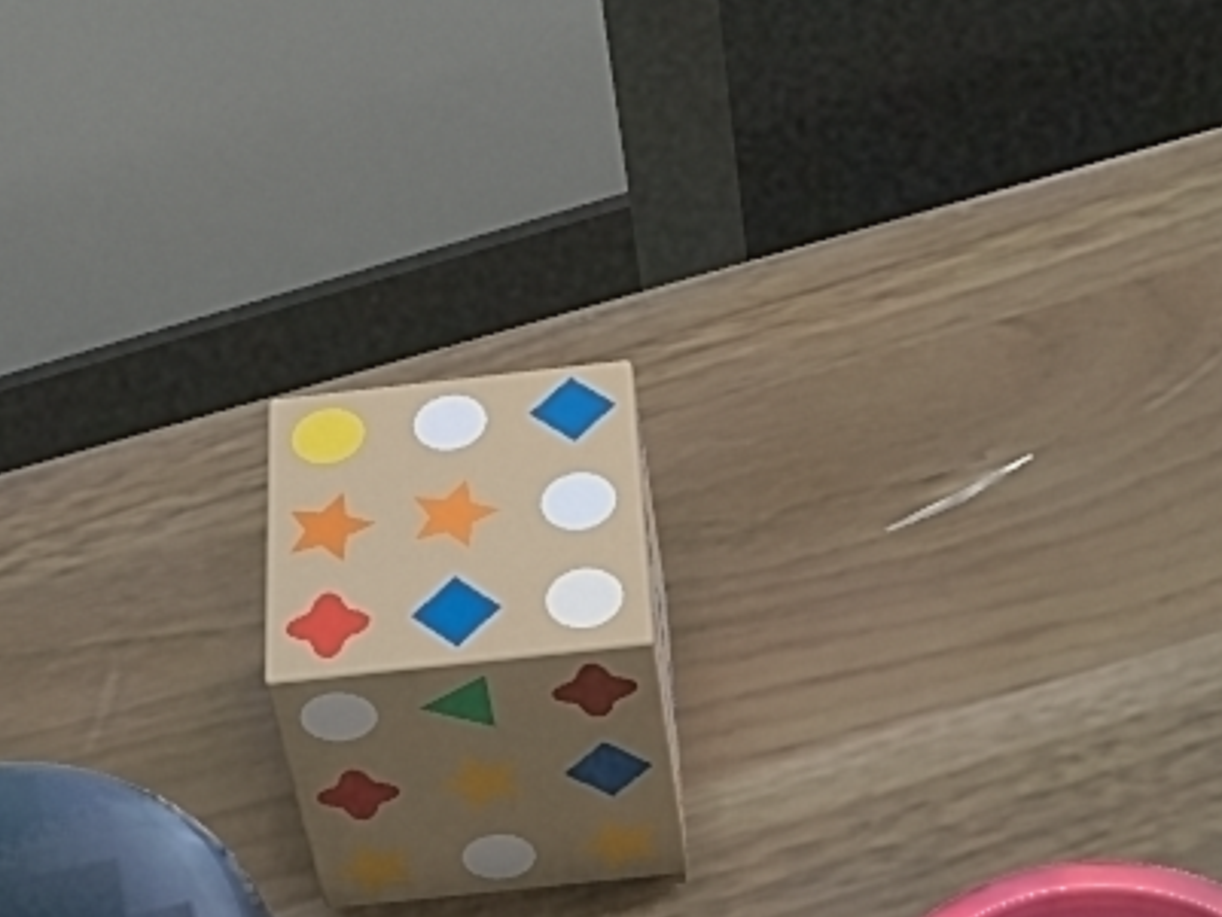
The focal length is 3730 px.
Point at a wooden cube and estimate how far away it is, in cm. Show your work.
Pixel: (483, 665)
Endpoints: (439, 380), (491, 892)
Apparent size = sqrt((491 - 439)^2 + (892 - 380)^2) = 515 px
Physical size: about 7.9 cm
Depth = focal length * physical size / apparent size = 3730 * 7.9 / 515 = 57.2 cm
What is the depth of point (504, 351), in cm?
65.7
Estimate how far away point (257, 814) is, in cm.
59.3
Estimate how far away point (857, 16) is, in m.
0.949
